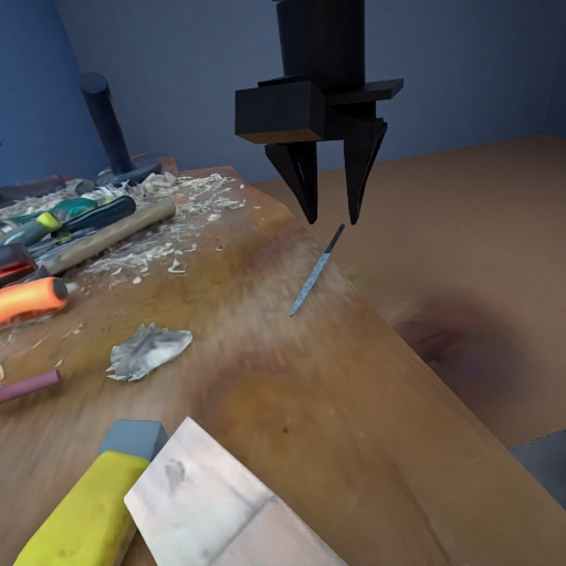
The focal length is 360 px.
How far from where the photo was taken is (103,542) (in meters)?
0.120

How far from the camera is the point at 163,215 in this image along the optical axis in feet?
1.330

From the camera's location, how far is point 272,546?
0.094 meters

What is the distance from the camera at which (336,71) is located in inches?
8.95

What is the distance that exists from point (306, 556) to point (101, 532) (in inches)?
3.06

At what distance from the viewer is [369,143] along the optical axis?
23.6 centimetres

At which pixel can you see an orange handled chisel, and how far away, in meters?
[34,302], 0.267 meters

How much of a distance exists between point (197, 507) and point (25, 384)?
5.49 inches

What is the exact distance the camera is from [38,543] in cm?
12.4

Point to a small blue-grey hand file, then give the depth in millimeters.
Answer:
(313, 275), 269 millimeters

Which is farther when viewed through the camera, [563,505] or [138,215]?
[563,505]

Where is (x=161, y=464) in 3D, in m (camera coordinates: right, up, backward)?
(-0.042, -0.064, -0.124)

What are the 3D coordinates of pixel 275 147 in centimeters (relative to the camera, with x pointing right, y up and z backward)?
(-0.5, 9.8, -25.7)

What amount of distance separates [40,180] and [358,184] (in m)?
0.561

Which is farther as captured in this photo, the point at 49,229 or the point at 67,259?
the point at 49,229

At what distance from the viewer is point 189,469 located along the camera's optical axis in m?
0.121

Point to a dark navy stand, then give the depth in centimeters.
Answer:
[94, 94], 41.5 centimeters

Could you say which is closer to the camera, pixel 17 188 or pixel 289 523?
pixel 289 523

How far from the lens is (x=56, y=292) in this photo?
0.272m

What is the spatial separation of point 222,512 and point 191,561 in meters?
0.014
